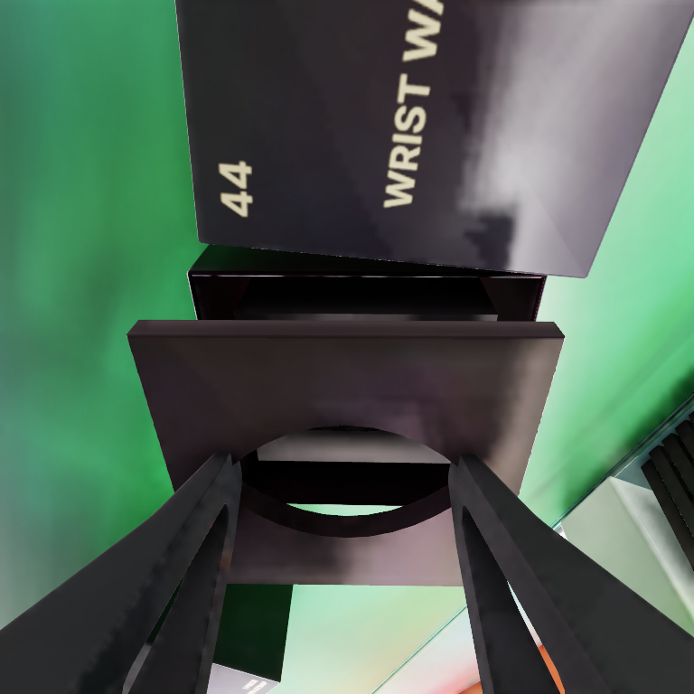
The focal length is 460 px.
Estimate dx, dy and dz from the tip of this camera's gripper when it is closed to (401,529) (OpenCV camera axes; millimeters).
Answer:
(16, 21, 5)

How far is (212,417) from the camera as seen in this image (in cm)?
10.6

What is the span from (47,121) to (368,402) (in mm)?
154

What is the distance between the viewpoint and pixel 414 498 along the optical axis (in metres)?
0.169

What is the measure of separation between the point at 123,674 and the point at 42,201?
174 millimetres

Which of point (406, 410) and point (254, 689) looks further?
point (254, 689)

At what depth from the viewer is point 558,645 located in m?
0.064

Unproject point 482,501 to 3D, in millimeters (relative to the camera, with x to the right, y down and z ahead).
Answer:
(28, 32, 94)

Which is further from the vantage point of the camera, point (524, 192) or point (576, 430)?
point (576, 430)

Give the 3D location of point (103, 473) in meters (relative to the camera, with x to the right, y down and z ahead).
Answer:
(-0.139, 0.072, 0.261)

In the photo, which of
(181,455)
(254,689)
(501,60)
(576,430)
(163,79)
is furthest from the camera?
(254,689)

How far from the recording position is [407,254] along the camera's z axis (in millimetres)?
112

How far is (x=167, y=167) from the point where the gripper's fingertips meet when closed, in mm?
124

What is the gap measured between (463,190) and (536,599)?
0.267 ft

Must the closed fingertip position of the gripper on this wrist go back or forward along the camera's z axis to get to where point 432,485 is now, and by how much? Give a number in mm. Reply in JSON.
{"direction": "forward", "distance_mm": 53}

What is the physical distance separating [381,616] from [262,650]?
0.372 feet

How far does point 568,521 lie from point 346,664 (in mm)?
241

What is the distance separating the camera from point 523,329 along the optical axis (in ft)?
0.314

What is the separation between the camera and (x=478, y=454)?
111 millimetres

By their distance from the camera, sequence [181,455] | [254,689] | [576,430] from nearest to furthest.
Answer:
[181,455] → [576,430] → [254,689]

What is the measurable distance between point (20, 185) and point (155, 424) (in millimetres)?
129

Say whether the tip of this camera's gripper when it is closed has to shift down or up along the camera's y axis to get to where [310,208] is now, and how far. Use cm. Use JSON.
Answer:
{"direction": "up", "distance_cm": 6.2}

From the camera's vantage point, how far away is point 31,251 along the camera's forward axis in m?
0.187

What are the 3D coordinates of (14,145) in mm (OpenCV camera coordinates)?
(-120, -72, 165)

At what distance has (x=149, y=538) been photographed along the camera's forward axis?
79 mm

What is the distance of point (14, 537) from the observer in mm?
297

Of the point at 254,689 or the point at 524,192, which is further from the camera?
the point at 254,689
